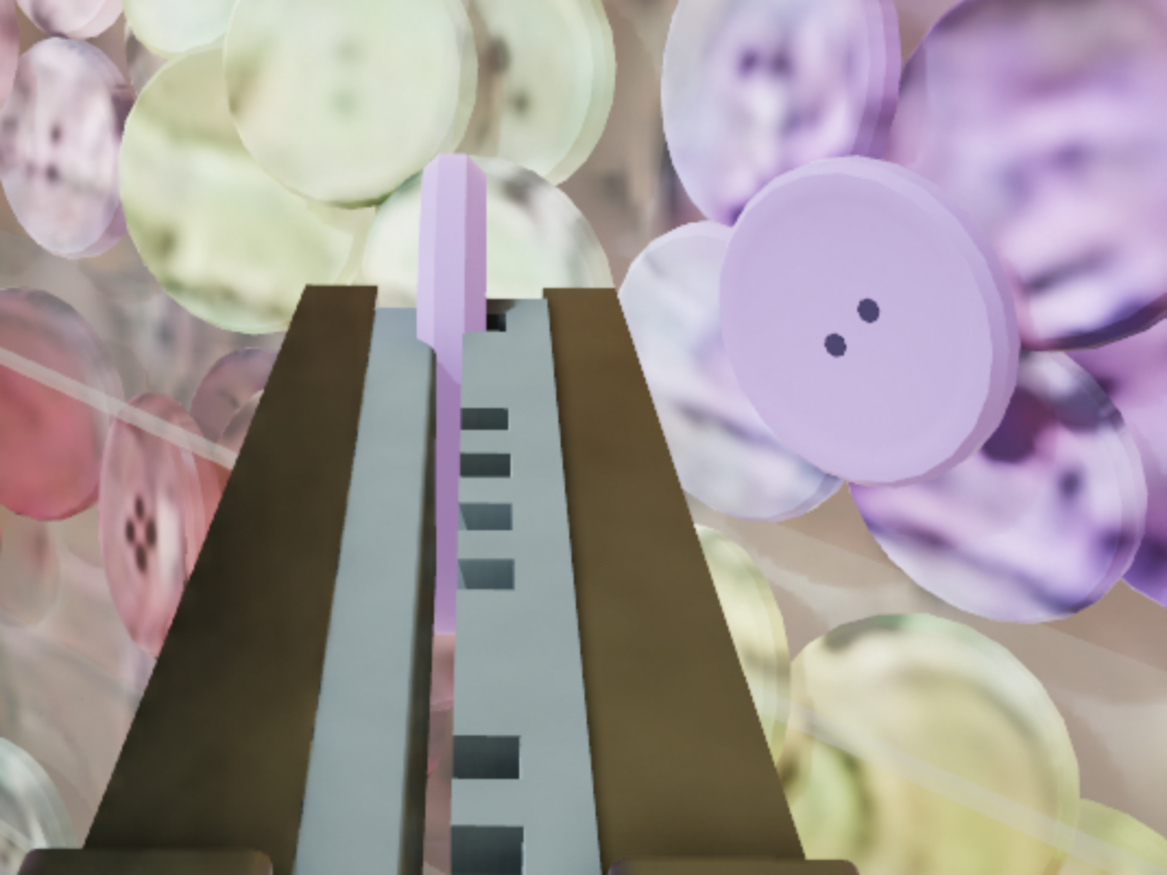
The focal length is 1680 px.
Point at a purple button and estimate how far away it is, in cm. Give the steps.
Location: (888, 265)
Edge pixels: (805, 163), (932, 479)
Size in the image = √((932 - 805)² + (479 - 163)²) = 341 px
Real size ≈ 2.3 cm
Distance from the camera = focal length · real size / size in the image = 1680 · 2.3 / 341 = 11.3 cm
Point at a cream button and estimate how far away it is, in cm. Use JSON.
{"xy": [343, 1], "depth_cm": 14.3}
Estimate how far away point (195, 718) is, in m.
0.050
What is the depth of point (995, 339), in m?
0.106
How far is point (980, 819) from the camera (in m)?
0.120
